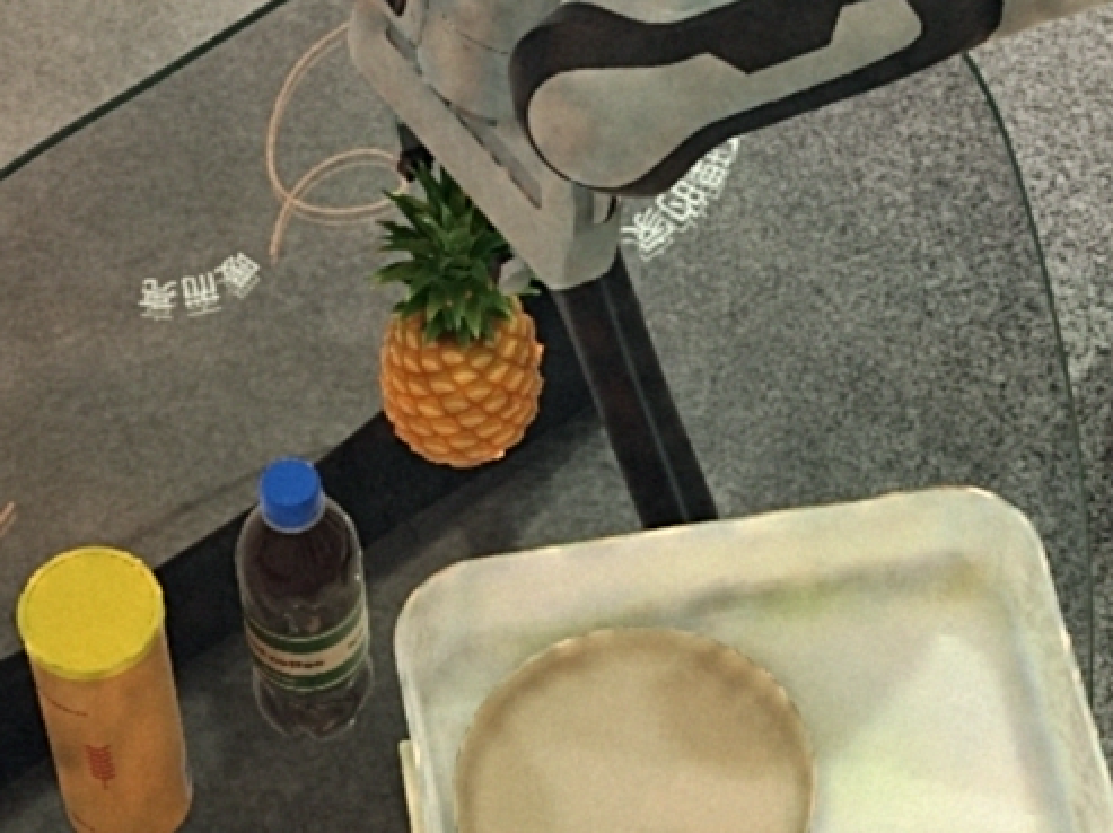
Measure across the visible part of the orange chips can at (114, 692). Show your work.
Actual span ~ 6.7 cm
Opposite edges: (41, 704), (173, 683)
Span in the image = sqrt((173 - 41)**2 + (704 - 683)**2) = 134 px
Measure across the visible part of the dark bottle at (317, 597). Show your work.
Actual span ~ 6.4 cm
Opposite edges: (241, 606), (365, 593)
Span in the image = sqrt((365 - 241)**2 + (606 - 593)**2) = 125 px
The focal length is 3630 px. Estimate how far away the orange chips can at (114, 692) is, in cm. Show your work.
Depth = focal length * actual span / span in the image = 3630 * 6.7 / 134 = 181.5 cm
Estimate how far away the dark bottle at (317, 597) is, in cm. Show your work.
Depth = focal length * actual span / span in the image = 3630 * 6.4 / 125 = 185.9 cm
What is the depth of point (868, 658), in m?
2.015
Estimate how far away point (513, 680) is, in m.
1.977
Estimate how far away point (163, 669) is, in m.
1.827
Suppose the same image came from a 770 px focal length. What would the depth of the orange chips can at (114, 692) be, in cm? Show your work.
Depth = focal length * actual span / span in the image = 770 * 6.7 / 134 = 38.5 cm
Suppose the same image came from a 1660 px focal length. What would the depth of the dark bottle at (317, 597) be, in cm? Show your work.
Depth = focal length * actual span / span in the image = 1660 * 6.4 / 125 = 85.0 cm
